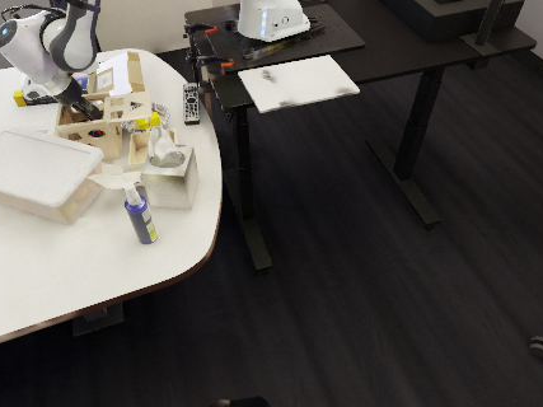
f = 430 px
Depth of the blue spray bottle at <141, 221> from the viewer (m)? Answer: ~0.99 m.
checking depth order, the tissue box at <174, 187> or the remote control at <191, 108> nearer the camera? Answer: The tissue box.
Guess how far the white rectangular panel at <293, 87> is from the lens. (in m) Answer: ~1.22 m.
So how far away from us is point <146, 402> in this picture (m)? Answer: ~1.53 m.
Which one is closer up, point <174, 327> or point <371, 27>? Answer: Point <371, 27>.
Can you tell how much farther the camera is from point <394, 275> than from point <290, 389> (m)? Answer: ~0.31 m.
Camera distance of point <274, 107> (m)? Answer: ~1.16 m.
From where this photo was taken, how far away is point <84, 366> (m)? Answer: ~1.61 m.
